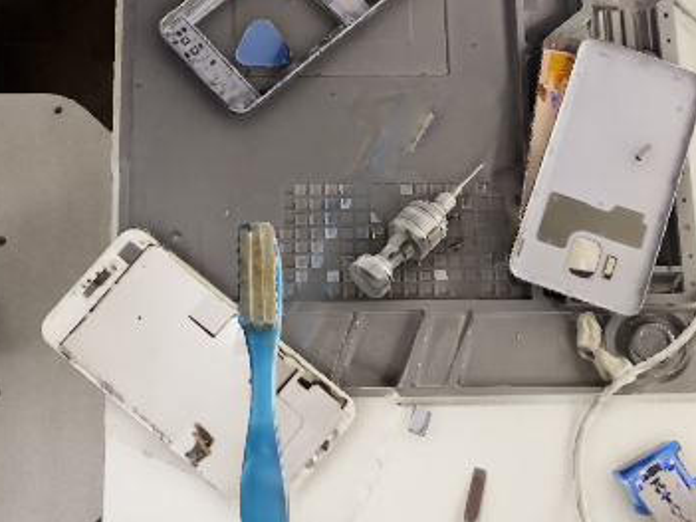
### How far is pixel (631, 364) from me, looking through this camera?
Maybe 35.6 cm.

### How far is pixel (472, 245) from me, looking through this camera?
Maybe 37.2 cm.

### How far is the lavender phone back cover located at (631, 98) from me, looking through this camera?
Maybe 39.7 cm.

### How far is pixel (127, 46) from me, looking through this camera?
Maybe 37.7 cm.

